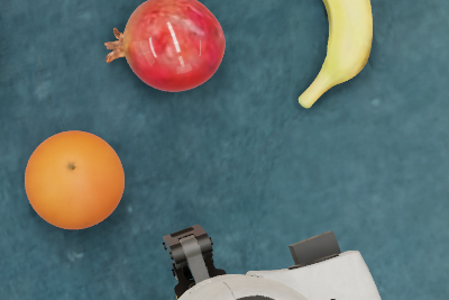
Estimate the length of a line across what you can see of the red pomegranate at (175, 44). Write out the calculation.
True size ≈ 8.1 cm
Endpoints: (129, 19), (218, 67)
Size in the image = √((218 − 129)² + (67 − 19)²) = 101 px
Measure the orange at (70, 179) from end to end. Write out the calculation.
True size ≈ 7.8 cm
Endpoints: (24, 179), (124, 179)
Size in the image = 124 − 24 = 100 px
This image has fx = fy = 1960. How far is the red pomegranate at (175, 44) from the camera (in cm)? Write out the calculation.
Distance from the camera = focal length × true size / size in the image = 1960 × 8.1 / 101 = 157.2 cm
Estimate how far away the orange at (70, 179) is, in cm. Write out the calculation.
Distance from the camera = focal length × true size / size in the image = 1960 × 7.8 / 100 = 152.9 cm
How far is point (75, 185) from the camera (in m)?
1.521
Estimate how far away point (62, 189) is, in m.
1.521
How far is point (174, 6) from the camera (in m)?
1.549
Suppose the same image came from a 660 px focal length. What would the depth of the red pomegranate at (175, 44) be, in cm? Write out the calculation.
Distance from the camera = focal length × true size / size in the image = 660 × 8.1 / 101 = 52.9 cm
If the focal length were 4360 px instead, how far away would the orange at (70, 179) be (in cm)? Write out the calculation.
Distance from the camera = focal length × true size / size in the image = 4360 × 7.8 / 100 = 340.1 cm
